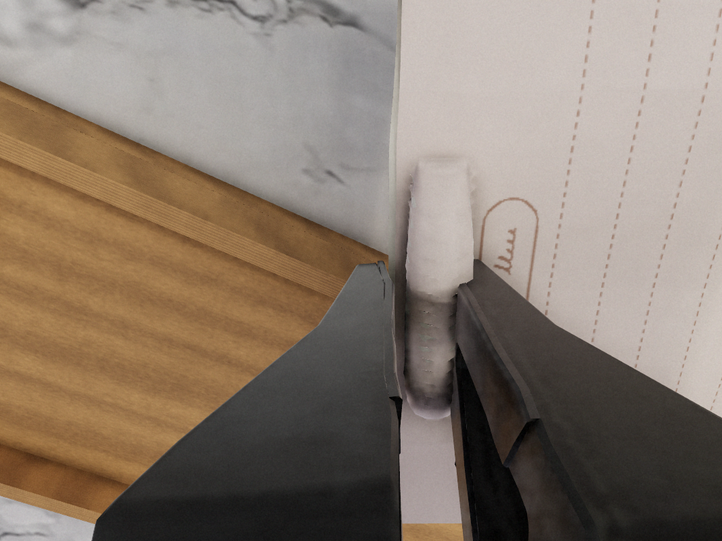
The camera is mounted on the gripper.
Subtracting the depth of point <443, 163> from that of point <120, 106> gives 12 centimetres.
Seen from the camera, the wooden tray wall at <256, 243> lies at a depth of 23 centimetres.
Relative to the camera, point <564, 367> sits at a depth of 7 centimetres.
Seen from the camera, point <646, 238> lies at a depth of 12 centimetres.
